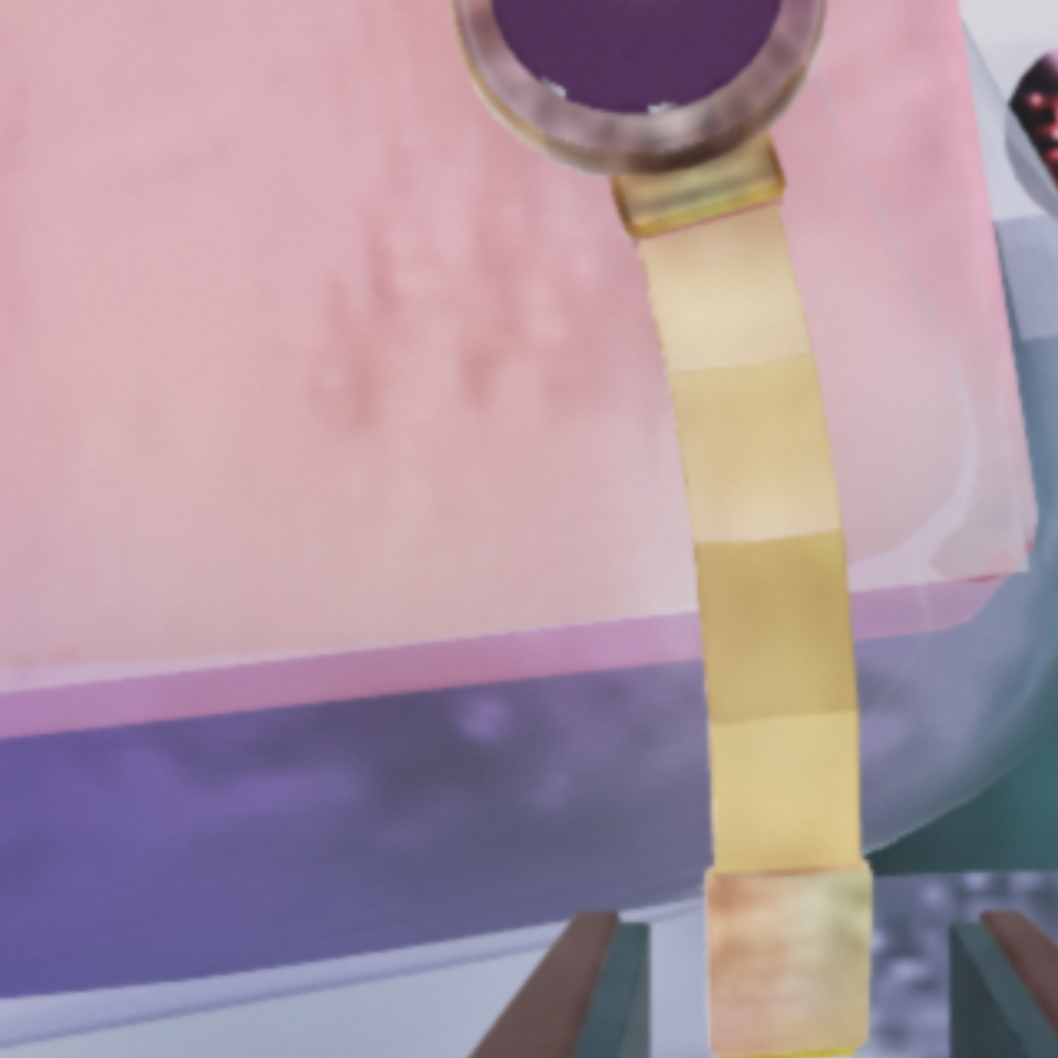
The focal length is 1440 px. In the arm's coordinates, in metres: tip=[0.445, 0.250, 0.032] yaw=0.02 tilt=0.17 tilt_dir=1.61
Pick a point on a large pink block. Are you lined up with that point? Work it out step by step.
Large pink block: at (967, 120)
Spot straight below the gripper: (794, 1002)
Error right in the picture ≈ 0.019 m
Error up in the picture ≈ 0.095 m
Picture right, in the arm's axes = (cos(yaw), sin(yaw)) = (cos(0.02), sin(0.02)) = (1.000, 0.020)
Picture up, in the arm's axes = (-sin(yaw), cos(yaw)) = (-0.020, 1.000)
Move = error right × picture right + error up × picture up = 0.019 × (1.000, 0.020) + 0.095 × (-0.020, 1.000) = (0.017, 0.095) m
Target = tip + move = (0.445, 0.250) + (0.017, 0.095) = (0.462, 0.345) m
Length of the move = √(0.017² + 0.095²) = 0.097 m
Lined up (within 0.02 m)? 0.097 ≥ 0.02, so no
